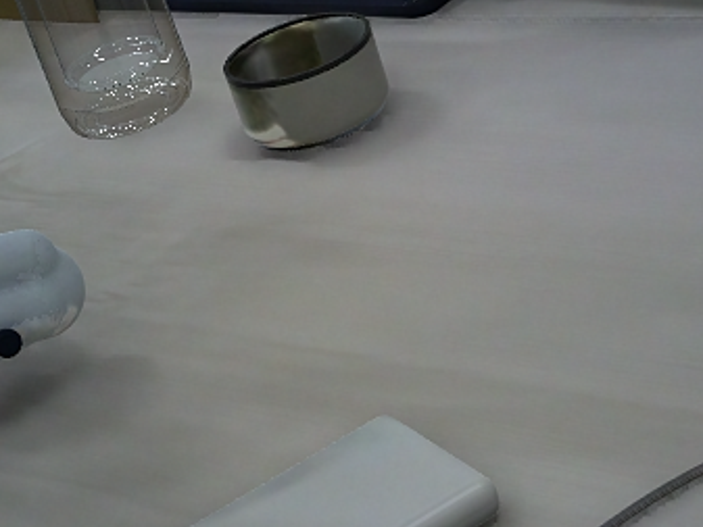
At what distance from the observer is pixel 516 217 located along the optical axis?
0.901 metres

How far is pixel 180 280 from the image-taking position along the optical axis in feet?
3.094

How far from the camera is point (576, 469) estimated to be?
733mm

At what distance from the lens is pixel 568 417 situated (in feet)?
2.499

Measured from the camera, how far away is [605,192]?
35.32 inches

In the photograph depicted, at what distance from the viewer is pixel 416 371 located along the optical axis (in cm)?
81.9

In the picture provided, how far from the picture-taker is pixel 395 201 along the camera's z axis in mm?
948

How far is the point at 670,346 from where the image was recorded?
78.2cm
